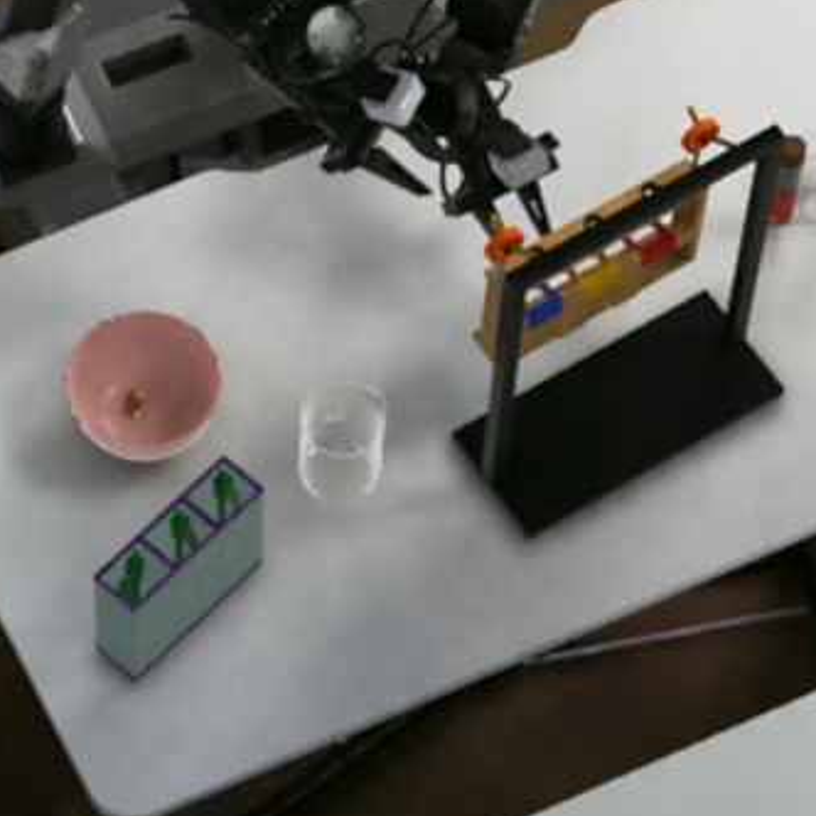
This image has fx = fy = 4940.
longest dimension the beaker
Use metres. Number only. 0.12
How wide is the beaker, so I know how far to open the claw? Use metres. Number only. 0.07
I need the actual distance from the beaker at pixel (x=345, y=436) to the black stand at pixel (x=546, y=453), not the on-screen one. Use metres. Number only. 0.19
